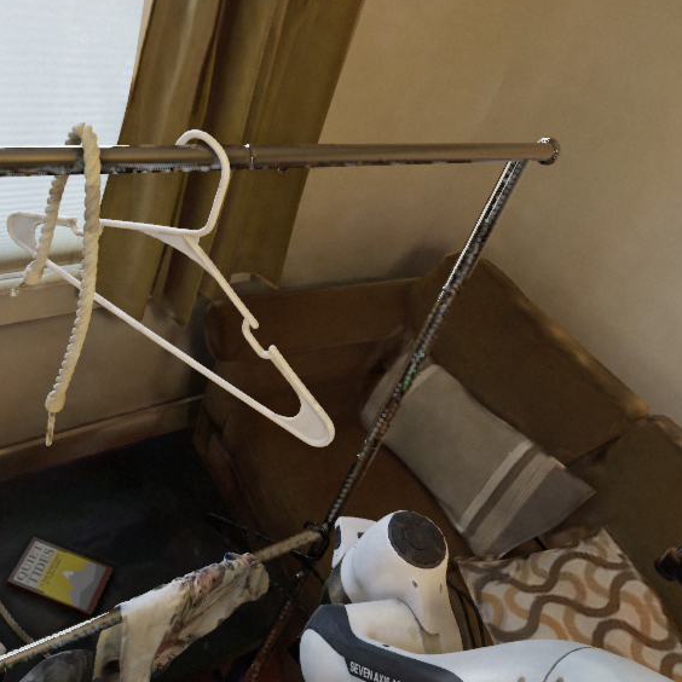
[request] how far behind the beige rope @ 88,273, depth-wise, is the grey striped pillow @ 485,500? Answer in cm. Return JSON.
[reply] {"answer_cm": 134}
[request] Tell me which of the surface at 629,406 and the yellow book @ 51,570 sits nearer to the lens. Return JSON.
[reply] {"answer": "yellow book @ 51,570"}
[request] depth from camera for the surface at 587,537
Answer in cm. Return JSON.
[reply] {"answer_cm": 176}
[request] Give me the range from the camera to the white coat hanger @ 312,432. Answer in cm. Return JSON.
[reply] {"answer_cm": 66}
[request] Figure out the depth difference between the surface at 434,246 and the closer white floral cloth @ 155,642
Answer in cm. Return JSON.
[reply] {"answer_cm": 158}
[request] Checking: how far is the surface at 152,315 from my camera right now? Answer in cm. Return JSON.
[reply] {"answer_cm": 206}
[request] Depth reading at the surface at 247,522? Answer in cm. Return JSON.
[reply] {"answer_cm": 196}
